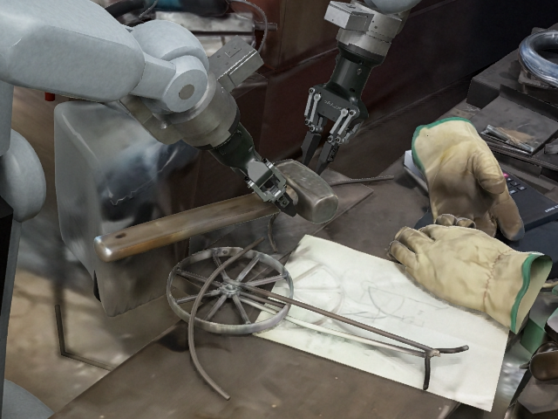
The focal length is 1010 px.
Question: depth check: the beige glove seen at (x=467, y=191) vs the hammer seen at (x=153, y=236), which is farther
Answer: The beige glove, it's more distant.

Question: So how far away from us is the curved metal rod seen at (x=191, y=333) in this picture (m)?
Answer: Estimated at 1.18 metres.

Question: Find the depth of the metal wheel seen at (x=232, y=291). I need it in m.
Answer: It's 1.25 metres away.

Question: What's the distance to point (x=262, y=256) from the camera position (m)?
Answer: 1.32 metres from the camera.

